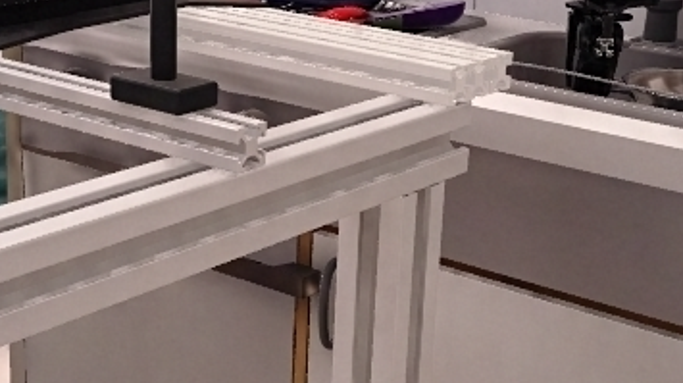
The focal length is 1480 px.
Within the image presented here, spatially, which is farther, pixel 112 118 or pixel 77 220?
pixel 112 118

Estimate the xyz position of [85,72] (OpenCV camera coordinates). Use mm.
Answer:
(-194, -91, 1116)

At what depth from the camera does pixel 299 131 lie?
71.4 centimetres

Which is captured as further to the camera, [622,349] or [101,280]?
[622,349]

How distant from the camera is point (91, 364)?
3.905 ft

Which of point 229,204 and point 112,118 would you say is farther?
point 112,118

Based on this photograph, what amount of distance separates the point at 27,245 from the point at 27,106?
0.179 meters

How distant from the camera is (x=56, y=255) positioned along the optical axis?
1.845ft

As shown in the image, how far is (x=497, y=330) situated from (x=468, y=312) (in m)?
0.023

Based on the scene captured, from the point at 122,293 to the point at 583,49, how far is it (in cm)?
43.1

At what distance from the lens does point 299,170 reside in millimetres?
676

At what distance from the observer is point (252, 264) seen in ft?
3.379

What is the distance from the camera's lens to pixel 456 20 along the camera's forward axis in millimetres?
1115

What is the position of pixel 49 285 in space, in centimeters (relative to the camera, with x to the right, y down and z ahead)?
(-11.5, 3.7, 57.8)

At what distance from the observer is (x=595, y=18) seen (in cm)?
97.3

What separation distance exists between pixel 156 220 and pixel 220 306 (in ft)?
1.597

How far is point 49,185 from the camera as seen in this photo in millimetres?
1174
